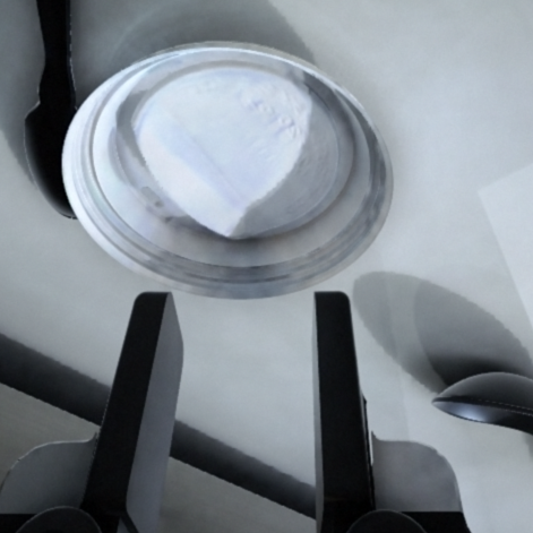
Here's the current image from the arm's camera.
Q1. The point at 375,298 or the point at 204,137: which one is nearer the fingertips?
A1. point at 204,137

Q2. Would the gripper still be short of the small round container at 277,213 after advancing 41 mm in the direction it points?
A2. yes

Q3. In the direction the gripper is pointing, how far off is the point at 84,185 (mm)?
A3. 57

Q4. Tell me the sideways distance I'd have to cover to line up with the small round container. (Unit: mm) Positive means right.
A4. +5

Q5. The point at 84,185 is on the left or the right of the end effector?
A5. left

